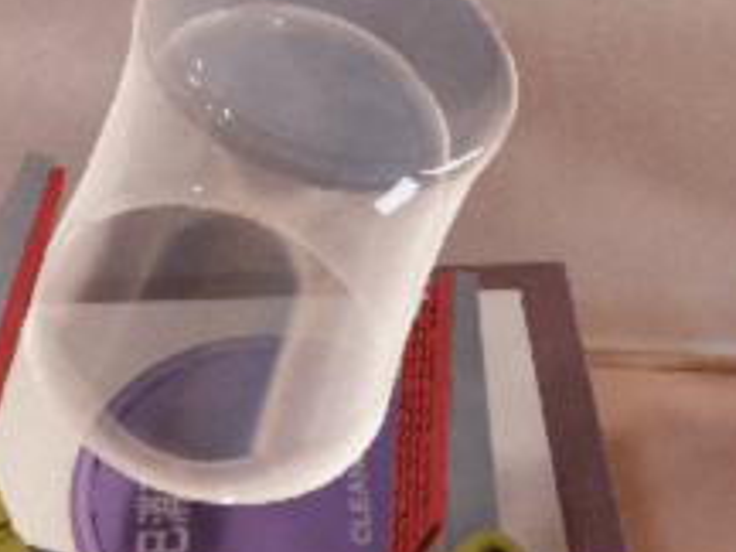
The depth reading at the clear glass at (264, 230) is 22 cm.
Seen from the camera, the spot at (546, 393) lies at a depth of 35 cm.
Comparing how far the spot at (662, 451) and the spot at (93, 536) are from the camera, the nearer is the spot at (93, 536).
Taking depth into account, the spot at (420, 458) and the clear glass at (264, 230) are 5 cm apart.
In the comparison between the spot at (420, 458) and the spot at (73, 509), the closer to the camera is the spot at (420, 458).
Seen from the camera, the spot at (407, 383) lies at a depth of 27 cm.
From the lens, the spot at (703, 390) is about 47 cm away.
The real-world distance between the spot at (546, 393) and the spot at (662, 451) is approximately 12 cm.
